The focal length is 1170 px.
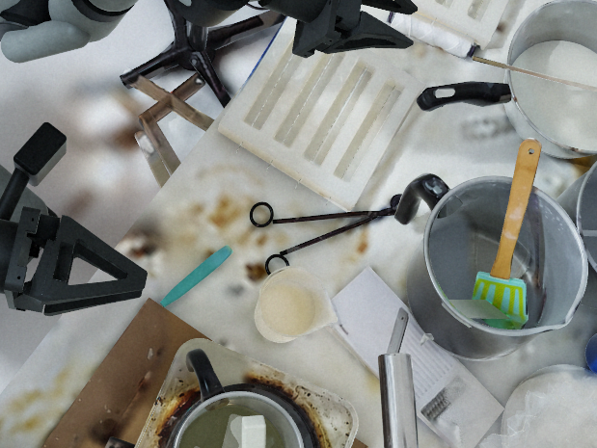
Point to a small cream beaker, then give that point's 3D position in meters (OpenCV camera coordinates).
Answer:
[299, 309], at (0.001, 0.092, 1.251)

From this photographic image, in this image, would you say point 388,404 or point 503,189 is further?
point 503,189

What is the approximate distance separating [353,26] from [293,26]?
34.7cm

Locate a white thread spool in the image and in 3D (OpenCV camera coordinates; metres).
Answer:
(454, 38), at (0.184, -0.219, 1.373)

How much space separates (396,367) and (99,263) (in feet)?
1.013

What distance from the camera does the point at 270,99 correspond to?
52.84 inches

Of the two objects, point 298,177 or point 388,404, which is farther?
point 298,177

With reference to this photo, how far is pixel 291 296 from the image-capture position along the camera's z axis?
4.110ft

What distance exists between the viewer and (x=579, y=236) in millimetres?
1211

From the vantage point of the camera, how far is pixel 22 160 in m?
0.909

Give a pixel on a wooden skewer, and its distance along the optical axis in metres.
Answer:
[543, 77], 1.334 metres

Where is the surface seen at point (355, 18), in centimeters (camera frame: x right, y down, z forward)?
(4.9, -17.7, 100.3)

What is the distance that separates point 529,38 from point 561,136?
0.404 feet

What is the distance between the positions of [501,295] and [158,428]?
397mm

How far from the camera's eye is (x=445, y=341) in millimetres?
1262

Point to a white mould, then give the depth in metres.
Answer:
[327,132], 1.343 metres

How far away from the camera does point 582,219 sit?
137.3 cm

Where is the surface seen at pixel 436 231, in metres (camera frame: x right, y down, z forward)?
(0.157, 0.009, 1.329)

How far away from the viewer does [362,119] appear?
4.373 ft

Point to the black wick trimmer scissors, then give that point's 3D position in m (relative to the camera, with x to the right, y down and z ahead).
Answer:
[390,211], at (0.104, -0.014, 1.330)

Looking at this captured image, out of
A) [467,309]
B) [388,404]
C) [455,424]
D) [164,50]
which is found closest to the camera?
[388,404]

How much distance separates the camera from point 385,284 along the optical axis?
1308 mm
